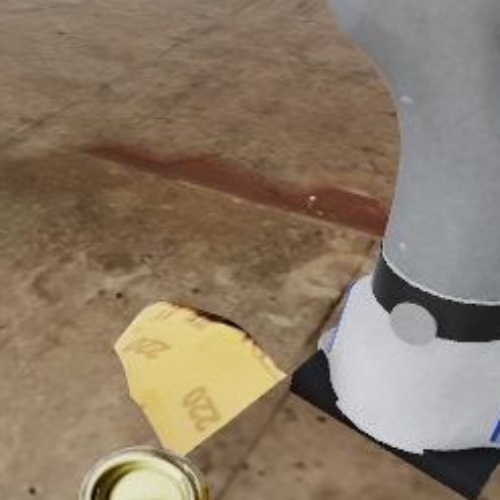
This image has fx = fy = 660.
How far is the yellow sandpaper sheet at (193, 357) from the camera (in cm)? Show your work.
Physical span: about 10.7 cm
Edges: (137, 402), (237, 323)
Apparent span = sqrt((237 - 137)^2 + (402 - 323)^2) = 127 px
Distance from the camera = focal length * physical span / apparent span = 660 * 10.7 / 127 = 55.6 cm
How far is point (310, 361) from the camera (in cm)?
58.7
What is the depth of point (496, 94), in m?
0.35
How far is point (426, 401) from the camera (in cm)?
49.2
